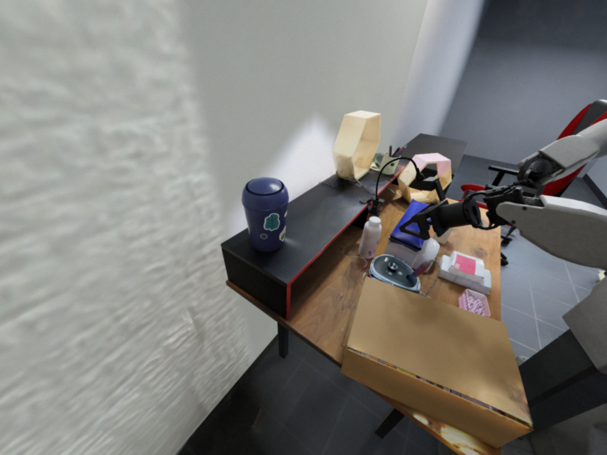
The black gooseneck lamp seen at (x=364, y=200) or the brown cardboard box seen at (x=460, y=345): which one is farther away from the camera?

the black gooseneck lamp

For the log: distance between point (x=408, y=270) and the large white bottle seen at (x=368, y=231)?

~7.1 inches

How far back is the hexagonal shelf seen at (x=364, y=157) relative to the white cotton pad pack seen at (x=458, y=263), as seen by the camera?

~15.2 inches

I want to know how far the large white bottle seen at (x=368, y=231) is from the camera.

~31.8 inches

